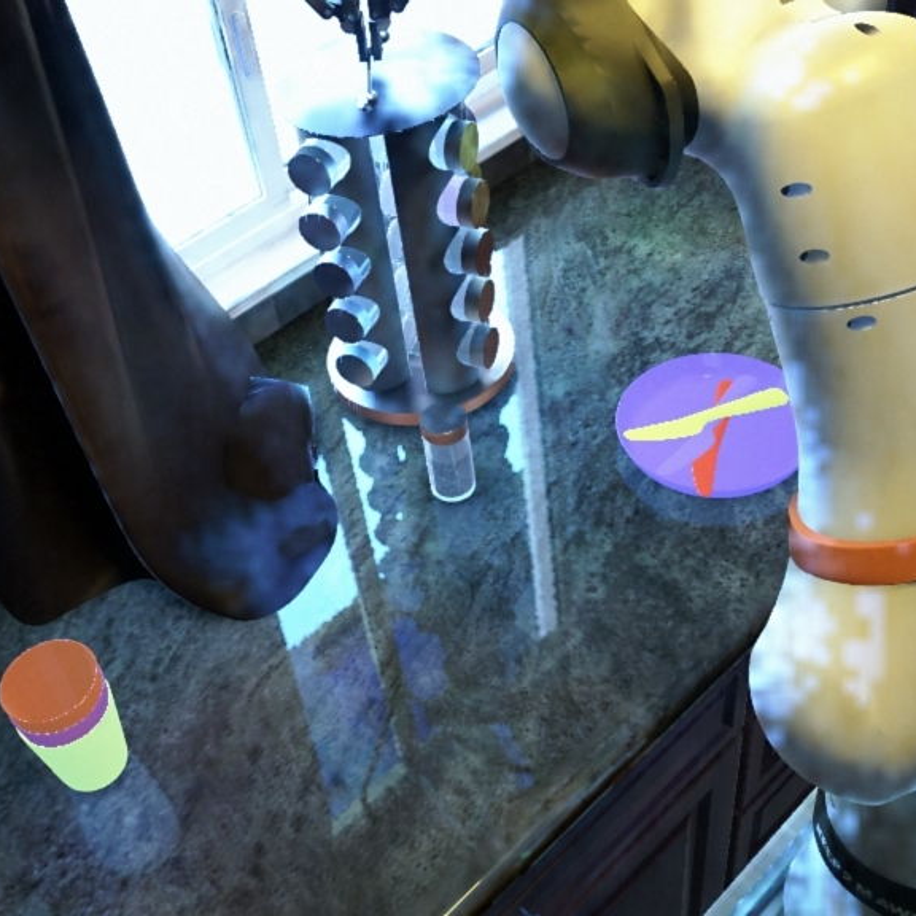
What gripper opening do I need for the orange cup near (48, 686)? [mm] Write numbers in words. seventy-seven millimetres
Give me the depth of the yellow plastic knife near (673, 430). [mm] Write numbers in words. one thousand one hundred ninety-one millimetres
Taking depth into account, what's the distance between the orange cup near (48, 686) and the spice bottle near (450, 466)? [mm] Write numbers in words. four hundred one millimetres
